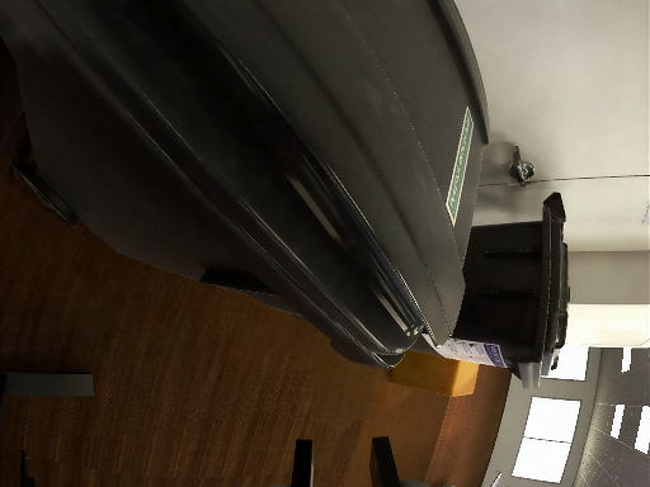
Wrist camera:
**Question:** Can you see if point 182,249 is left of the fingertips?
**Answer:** Yes.

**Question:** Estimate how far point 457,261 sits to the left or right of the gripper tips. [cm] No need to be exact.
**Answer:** right: 11

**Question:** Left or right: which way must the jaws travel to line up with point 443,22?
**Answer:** right

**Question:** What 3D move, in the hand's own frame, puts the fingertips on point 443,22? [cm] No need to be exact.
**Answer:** right: 14; up: 34; forward: 23

